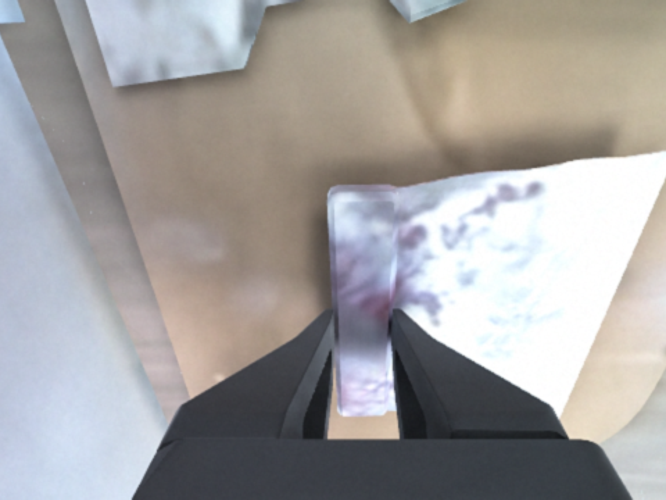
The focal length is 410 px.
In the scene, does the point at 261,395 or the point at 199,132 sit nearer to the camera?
the point at 261,395

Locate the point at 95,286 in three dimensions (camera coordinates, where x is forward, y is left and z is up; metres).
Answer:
(0.168, 0.093, -0.014)

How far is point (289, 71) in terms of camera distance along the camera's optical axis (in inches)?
4.82

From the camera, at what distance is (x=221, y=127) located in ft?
0.44

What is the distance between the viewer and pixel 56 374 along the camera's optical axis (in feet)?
0.48

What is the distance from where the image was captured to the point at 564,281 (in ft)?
0.43

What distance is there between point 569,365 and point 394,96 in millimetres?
122

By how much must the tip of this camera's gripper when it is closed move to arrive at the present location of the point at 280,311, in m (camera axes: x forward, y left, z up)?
(0.030, 0.032, 0.000)

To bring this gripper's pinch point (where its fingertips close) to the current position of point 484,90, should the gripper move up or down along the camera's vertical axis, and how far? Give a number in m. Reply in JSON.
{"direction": "up", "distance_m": 0.074}

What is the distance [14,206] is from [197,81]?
0.07 meters

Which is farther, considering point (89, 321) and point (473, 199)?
point (89, 321)

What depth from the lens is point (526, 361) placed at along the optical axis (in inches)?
5.95

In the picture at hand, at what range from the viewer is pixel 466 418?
65 millimetres

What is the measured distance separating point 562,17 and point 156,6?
111 mm

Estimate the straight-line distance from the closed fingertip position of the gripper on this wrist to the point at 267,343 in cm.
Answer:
5.9

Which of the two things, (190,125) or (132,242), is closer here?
(190,125)

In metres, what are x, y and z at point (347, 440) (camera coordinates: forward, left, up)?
(0.063, -0.002, -0.029)

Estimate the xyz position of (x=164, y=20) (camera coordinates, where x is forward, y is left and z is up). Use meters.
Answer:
(0.115, 0.045, 0.063)

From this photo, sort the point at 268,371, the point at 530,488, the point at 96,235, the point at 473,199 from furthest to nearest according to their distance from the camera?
the point at 96,235
the point at 473,199
the point at 268,371
the point at 530,488

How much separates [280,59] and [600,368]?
188mm

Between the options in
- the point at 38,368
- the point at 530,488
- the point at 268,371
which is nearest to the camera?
the point at 530,488

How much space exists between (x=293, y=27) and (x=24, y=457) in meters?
0.15

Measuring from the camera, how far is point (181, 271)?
0.17 meters

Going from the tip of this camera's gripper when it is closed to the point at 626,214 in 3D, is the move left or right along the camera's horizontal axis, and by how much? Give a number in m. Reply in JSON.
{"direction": "right", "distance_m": 0.077}

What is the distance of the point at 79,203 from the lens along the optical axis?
6.14 inches

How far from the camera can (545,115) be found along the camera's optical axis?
0.405 feet

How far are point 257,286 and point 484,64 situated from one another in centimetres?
11.4
